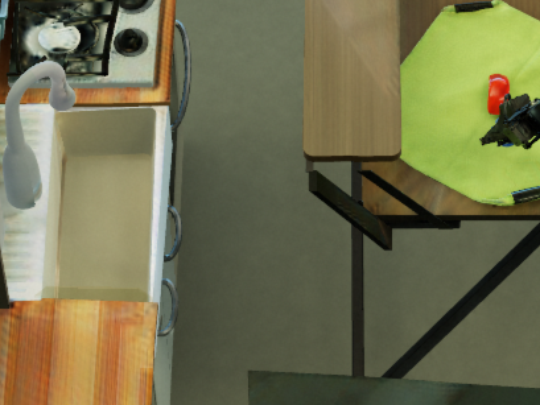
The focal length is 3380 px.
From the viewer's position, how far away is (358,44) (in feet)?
14.473

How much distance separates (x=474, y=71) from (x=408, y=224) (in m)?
0.246

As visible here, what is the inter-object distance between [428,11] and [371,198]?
31.2 cm

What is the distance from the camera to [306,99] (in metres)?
4.366

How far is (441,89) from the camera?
4519 mm

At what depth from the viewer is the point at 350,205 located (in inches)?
172.01

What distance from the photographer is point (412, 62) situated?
4.544 meters

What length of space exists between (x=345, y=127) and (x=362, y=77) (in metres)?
0.081

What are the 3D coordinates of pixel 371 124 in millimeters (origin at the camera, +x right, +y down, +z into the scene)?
(131, -100, 4343)

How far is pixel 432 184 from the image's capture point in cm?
444.2

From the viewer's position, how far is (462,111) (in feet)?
14.763

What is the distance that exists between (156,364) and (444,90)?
23.40 inches

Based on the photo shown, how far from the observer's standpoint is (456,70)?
4536mm

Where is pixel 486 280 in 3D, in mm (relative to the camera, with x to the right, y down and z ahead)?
(296, 107, 4619)

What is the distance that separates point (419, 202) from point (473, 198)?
0.071 m

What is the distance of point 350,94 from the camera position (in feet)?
14.334

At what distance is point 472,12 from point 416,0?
0.079m

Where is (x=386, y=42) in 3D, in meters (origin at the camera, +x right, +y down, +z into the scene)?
(0.152, -0.209, 4.411)
